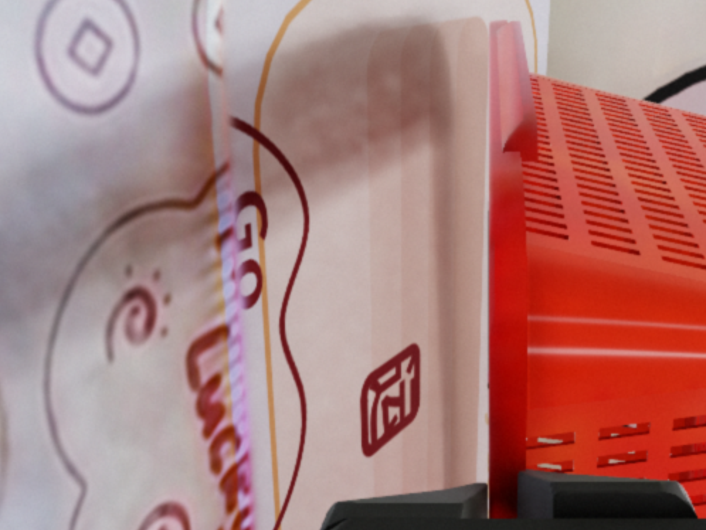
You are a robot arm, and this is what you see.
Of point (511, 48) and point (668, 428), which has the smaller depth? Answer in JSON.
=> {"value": "point (668, 428)"}
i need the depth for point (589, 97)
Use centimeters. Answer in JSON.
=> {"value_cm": 36.4}
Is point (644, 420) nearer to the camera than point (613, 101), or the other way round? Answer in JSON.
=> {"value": "point (644, 420)"}
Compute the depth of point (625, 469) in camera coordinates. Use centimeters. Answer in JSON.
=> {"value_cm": 21.2}
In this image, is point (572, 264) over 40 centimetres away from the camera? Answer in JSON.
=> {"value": false}
